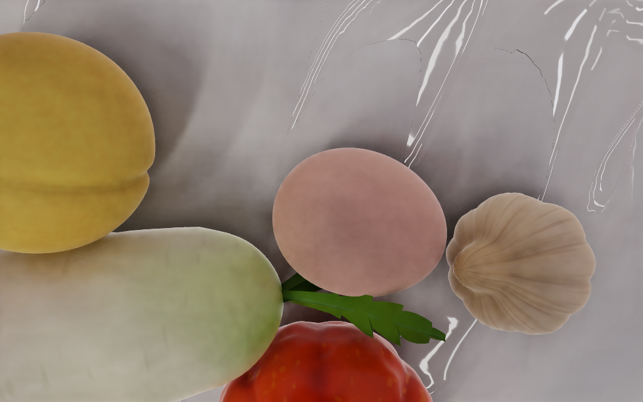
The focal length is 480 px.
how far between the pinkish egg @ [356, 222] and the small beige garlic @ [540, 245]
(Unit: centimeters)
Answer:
About 5.6 cm.
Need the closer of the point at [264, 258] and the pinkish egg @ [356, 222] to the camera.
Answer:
The pinkish egg @ [356, 222].
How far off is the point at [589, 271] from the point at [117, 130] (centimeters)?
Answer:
About 13.7 cm.
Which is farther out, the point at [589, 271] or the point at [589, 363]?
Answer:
The point at [589, 363].
